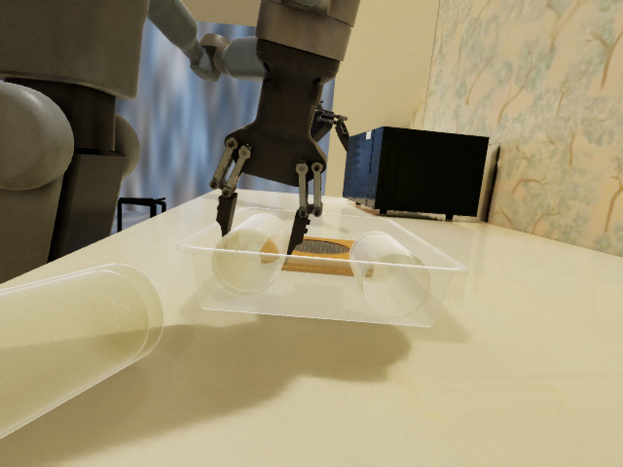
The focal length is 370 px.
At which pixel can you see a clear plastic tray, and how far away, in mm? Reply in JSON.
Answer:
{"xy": [330, 292], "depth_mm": 318}

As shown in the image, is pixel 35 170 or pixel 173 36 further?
pixel 173 36

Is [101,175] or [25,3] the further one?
[101,175]

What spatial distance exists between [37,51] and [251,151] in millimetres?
417

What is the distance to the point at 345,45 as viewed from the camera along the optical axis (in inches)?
11.53

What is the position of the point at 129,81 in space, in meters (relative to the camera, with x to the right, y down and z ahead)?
(-0.304, -0.255, 0.627)

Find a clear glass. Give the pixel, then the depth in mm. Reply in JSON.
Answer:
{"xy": [69, 322], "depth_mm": 174}

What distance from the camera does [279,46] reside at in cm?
27.7

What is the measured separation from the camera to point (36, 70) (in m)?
0.524

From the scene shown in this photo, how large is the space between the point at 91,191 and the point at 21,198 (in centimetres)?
9.6

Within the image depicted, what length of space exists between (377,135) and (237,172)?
981mm

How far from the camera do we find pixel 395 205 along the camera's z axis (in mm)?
1226

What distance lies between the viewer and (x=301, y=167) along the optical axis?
33.0 centimetres

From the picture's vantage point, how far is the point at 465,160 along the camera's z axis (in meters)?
1.224

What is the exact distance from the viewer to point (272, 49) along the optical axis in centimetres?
28.1

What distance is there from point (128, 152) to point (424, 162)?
874 millimetres

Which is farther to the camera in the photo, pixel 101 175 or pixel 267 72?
pixel 101 175

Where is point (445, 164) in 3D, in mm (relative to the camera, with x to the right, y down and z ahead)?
(436, -224, 1219)

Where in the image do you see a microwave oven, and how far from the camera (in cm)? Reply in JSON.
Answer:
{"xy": [372, 159], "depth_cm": 127.3}

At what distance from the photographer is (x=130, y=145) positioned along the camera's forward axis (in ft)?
2.351
